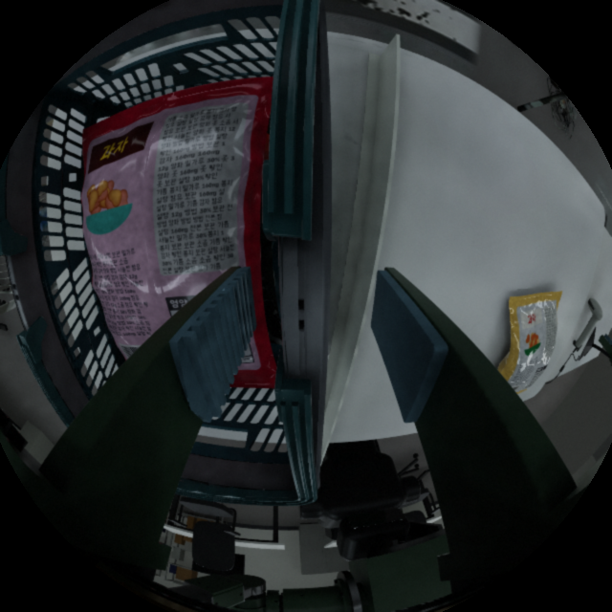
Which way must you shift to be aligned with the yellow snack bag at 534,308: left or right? right
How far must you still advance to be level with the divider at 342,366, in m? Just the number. 0.123
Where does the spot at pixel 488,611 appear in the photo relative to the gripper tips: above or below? below
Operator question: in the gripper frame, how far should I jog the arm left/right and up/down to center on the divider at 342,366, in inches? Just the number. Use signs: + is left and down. (-1.4, 5.5)
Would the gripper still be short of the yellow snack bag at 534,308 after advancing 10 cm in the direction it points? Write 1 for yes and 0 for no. 1
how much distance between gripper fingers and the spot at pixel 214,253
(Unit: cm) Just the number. 7.3
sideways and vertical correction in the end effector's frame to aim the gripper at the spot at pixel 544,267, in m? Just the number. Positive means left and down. (-0.396, 0.012)
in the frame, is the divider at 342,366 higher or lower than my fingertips lower
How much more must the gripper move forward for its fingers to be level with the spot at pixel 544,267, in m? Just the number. 0.183
